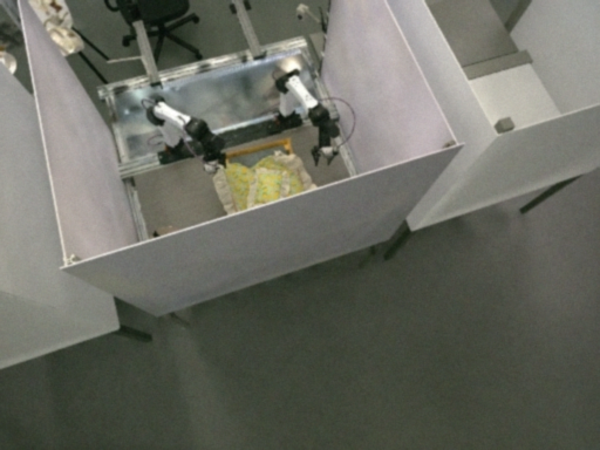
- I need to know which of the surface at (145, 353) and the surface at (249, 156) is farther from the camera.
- the surface at (145, 353)
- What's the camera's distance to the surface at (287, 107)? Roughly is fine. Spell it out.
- seven feet
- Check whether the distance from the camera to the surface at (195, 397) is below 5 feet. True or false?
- false
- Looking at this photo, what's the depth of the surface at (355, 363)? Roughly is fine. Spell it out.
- nine feet
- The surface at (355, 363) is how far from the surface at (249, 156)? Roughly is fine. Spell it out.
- five feet
